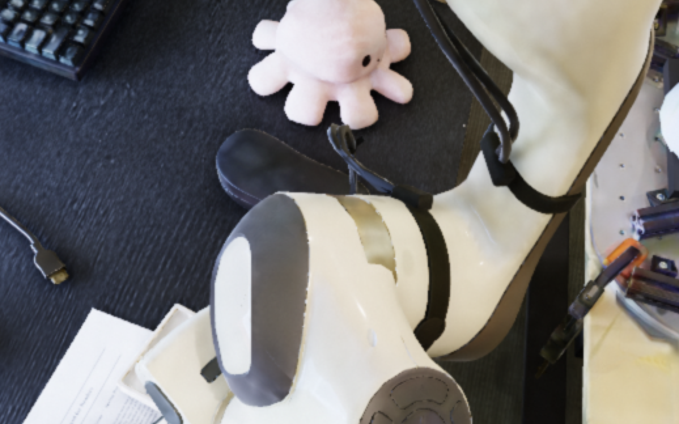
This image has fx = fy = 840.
If you measured straight from the black cable at (56, 272) to point (261, 170) with a ruler, what would you get? Roughly is fine.
approx 22 centimetres
If you measured straight from point (94, 46) to point (486, 212) with a ruler, what would you get? Roughly is fine.
approx 63 centimetres
If you measured straight from point (505, 191) to point (390, 145) with a ruler, what would you get? Roughly is fine.
approx 47 centimetres
